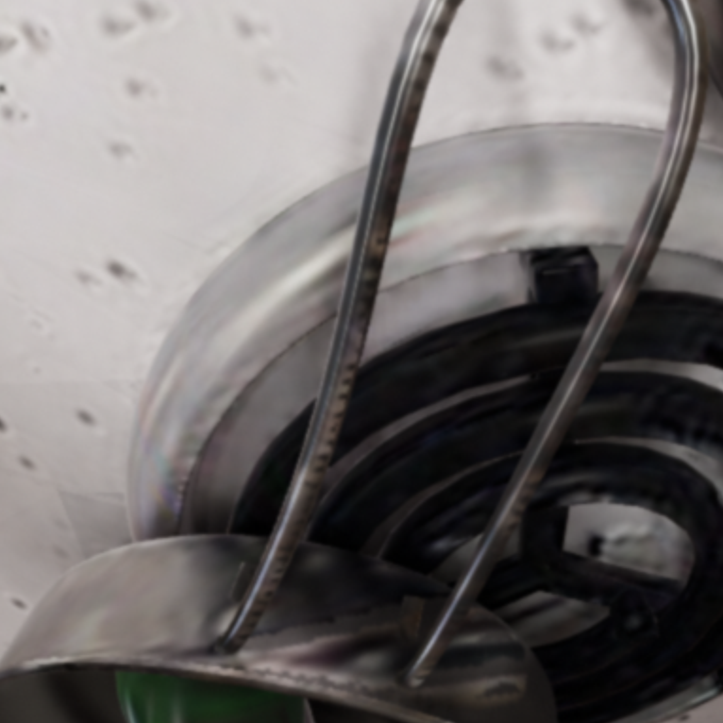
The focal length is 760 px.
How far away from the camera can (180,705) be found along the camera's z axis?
0.277ft

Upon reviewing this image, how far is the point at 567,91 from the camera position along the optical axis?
0.082 meters

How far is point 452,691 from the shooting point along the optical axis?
8.1 centimetres

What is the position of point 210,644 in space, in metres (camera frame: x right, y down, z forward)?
(-0.016, 0.031, 0.077)

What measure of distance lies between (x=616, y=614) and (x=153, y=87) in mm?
103

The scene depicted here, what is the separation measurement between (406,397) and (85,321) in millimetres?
47

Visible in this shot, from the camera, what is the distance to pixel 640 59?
0.260ft

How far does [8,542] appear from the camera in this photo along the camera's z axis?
0.427 ft

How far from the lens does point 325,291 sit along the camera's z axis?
8.5 cm

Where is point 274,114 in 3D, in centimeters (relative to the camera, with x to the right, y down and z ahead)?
(-1.0, -2.9, 8.4)

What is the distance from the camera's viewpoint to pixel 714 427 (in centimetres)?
8.7

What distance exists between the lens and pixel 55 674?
0.121 m

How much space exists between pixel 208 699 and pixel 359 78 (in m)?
0.076
